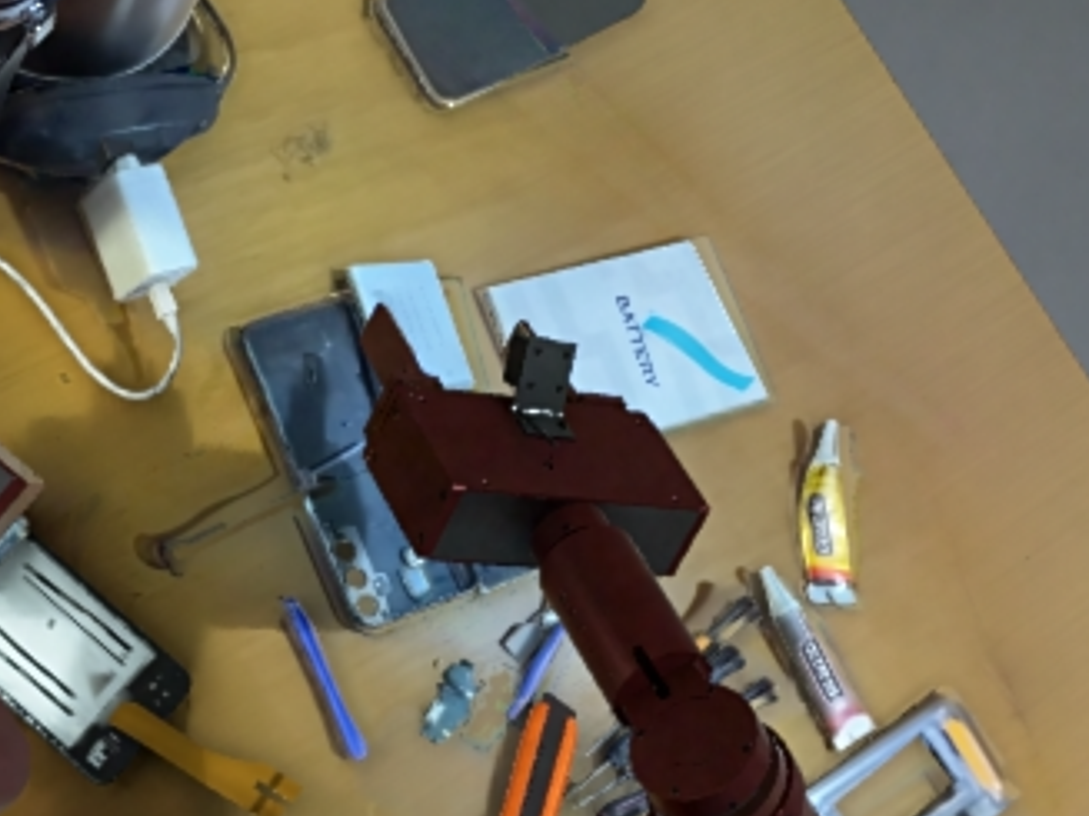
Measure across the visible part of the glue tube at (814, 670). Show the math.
Real size ≈ 7.7 cm
Endpoints: (782, 618), (857, 738)
Size in pixels = √((857 − 782)² + (738 − 618)²) = 142 px
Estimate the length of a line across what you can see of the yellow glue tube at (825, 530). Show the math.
Real size ≈ 7.9 cm
Endpoints: (822, 463), (829, 605)
Size in pixels = √((829 − 822)² + (605 − 463)²) = 142 px
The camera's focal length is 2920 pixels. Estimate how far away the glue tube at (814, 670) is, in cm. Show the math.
Distance from the camera = focal length × real size / size in pixels = 2920 × 7.7 / 142 = 158.3 cm
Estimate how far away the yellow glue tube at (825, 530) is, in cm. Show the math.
Distance from the camera = focal length × real size / size in pixels = 2920 × 7.9 / 142 = 162.5 cm
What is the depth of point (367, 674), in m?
1.480
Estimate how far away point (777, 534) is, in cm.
159.7
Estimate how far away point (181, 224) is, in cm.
145.5
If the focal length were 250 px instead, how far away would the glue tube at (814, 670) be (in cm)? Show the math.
Distance from the camera = focal length × real size / size in pixels = 250 × 7.7 / 142 = 13.6 cm
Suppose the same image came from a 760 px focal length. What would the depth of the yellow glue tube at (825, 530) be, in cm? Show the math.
Distance from the camera = focal length × real size / size in pixels = 760 × 7.9 / 142 = 42.3 cm
